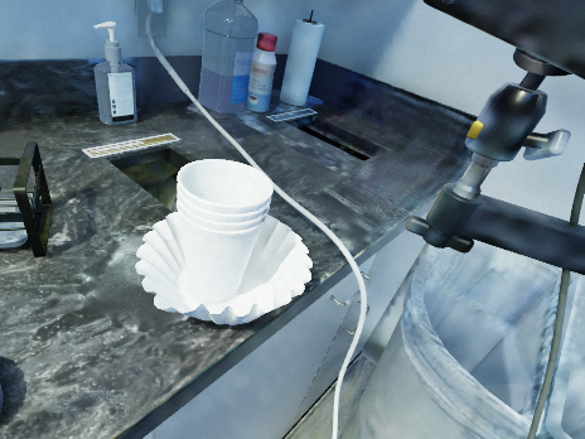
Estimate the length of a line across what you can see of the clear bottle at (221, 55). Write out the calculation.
True span ≈ 11.1 cm
Edge pixels: (203, 54), (251, 57)
Span in pixels = √((251 - 203)² + (57 - 54)²) = 48 px
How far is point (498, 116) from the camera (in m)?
0.180
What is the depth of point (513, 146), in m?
0.185
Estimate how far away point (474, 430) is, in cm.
54.4
